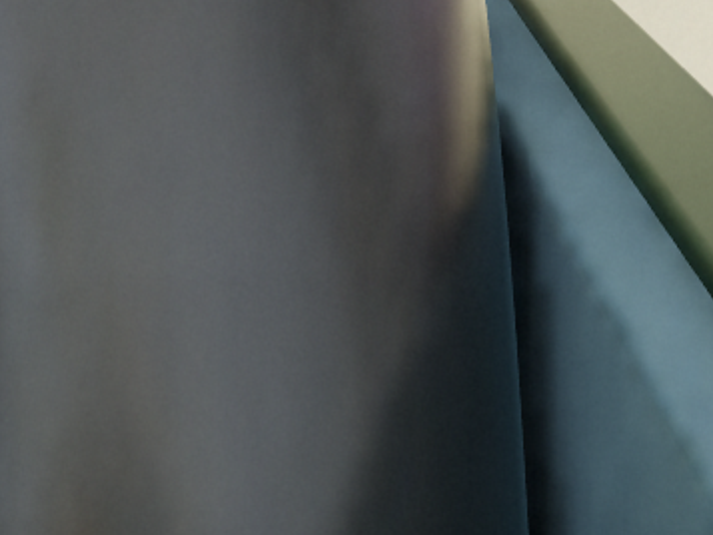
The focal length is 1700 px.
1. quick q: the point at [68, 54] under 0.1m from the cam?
Yep
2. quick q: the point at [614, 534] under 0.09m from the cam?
Yep
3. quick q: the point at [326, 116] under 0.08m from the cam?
Yep
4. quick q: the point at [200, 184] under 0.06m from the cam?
Yep
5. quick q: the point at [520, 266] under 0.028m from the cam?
Nope
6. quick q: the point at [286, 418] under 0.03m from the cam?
Nope
